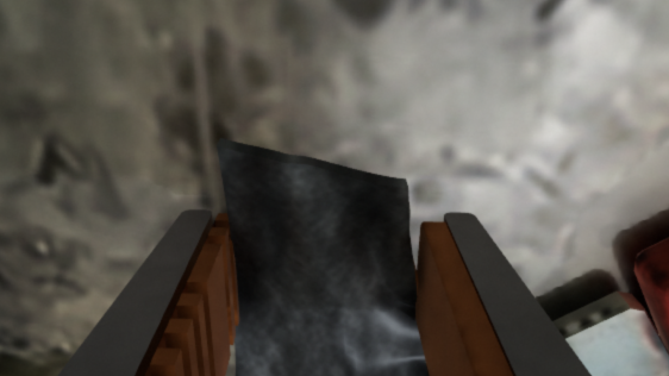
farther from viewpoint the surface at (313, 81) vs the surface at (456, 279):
The surface at (313, 81).
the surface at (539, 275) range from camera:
10.4 cm.
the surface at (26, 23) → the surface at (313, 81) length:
4.8 cm.
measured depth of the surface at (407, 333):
7.3 cm.
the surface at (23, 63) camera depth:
8.8 cm.
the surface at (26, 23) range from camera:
8.5 cm.
